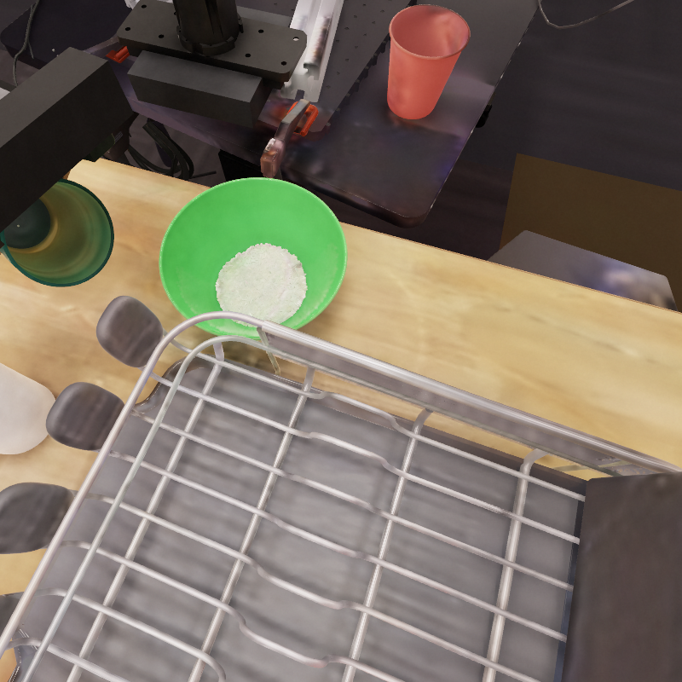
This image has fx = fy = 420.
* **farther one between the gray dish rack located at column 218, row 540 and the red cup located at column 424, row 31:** red cup
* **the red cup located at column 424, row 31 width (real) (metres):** 0.07
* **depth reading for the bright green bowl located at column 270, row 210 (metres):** 0.40
